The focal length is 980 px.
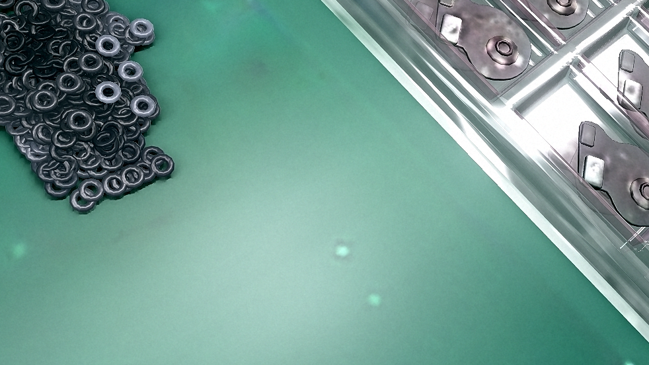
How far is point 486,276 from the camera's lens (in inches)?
8.67

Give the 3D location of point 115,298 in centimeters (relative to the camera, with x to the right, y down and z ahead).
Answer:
(-4.1, 2.3, 19.6)

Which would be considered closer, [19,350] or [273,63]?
[19,350]

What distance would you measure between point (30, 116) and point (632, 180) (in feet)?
0.451

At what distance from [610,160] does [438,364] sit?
6.7cm

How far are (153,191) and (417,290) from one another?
0.061 metres

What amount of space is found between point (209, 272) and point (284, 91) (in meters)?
0.049

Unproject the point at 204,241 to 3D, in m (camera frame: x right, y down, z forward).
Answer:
(-0.025, 0.012, 0.207)

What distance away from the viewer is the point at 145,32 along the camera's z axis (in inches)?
8.70

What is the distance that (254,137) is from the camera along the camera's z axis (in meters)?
0.221

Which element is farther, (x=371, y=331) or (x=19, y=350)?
(x=371, y=331)

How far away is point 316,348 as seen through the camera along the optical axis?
0.202 metres

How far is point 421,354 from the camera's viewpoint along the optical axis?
20.8 centimetres

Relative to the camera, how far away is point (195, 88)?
0.223 m

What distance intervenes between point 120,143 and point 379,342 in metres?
0.069

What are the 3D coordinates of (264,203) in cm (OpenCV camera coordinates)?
(-1.3, 0.5, 21.4)

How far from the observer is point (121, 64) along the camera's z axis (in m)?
0.213

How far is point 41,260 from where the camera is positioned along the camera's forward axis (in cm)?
19.6

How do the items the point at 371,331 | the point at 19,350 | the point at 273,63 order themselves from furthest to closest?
the point at 273,63 > the point at 371,331 > the point at 19,350

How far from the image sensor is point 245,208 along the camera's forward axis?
0.212 metres

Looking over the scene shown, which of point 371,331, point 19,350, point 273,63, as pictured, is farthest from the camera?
point 273,63

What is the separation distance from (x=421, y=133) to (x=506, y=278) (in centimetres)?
4.0
